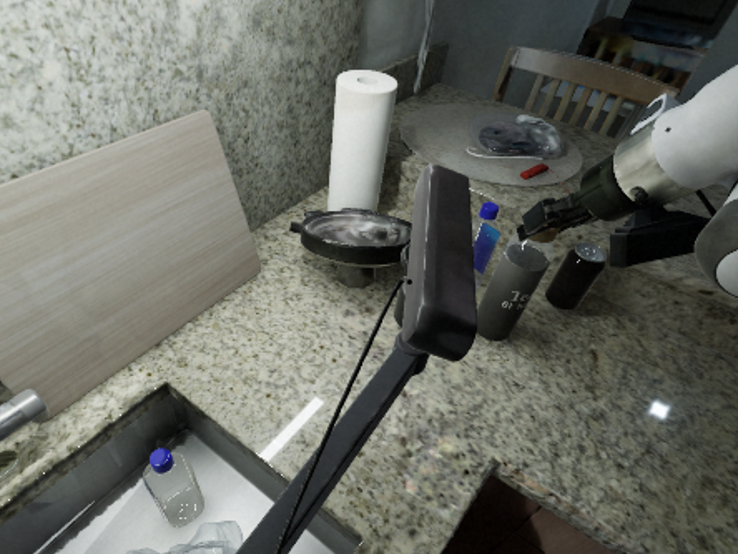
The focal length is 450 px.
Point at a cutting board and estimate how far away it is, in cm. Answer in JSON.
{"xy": [10, 281], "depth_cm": 56.7}
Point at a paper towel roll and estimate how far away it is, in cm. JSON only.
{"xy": [361, 173], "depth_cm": 91.8}
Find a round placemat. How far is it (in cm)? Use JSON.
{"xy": [447, 148], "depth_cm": 102.8}
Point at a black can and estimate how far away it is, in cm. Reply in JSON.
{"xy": [587, 265], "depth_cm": 78.4}
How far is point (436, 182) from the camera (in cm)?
31.1
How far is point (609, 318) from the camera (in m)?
0.862
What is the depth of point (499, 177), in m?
0.956
